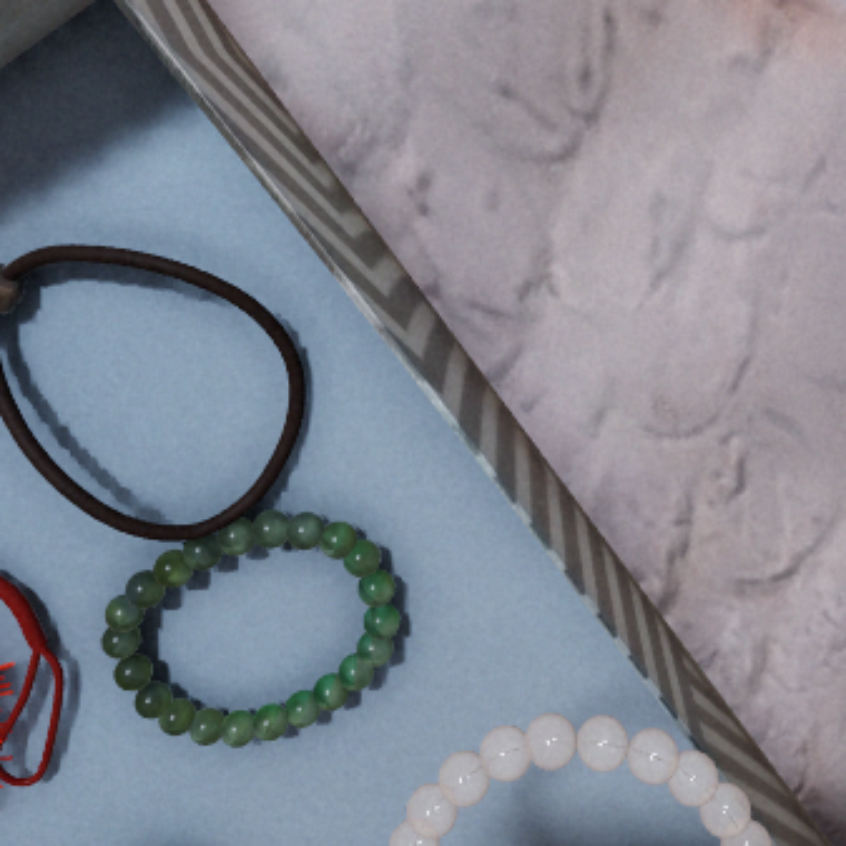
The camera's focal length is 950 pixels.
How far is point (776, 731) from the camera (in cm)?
22.8
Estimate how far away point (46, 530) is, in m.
0.204
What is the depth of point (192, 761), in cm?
22.5
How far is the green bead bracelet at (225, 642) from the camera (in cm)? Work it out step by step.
Real size ≈ 6.5 cm
Endpoints: (121, 687), (389, 573)
Size in the image = √((389 − 121)² + (687 − 573)²) = 291 px
Depth = focal length × real size ÷ size in the image = 950 × 6.5 ÷ 291 = 21.2 cm
